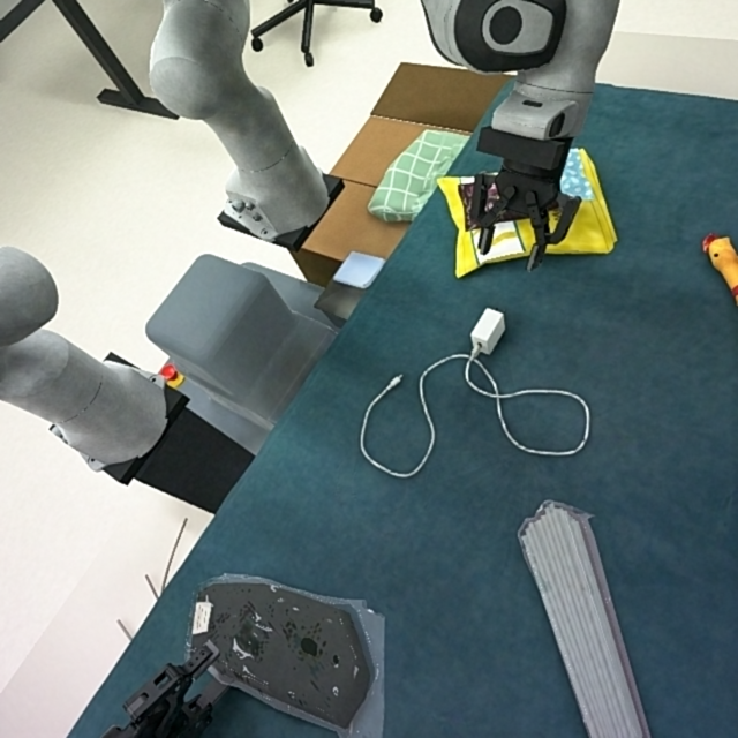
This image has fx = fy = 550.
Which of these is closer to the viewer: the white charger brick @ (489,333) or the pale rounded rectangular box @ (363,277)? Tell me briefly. The white charger brick sits closer.
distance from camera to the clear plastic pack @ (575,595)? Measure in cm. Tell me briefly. That's 61.9 centimeters.
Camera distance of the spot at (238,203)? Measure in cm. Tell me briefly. The camera is 101.5 centimeters from the spot at (238,203).
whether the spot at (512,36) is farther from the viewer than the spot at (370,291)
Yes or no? no
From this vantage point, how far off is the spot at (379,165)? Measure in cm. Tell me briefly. I'd say 135.3 centimeters.
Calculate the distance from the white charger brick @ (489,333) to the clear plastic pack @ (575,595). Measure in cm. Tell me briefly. My estimate is 35.2 centimeters.
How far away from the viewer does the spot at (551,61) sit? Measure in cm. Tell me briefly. It's roughly 57.7 centimeters from the lens.
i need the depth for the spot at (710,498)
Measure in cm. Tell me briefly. The camera is 64.8 centimeters from the spot at (710,498).
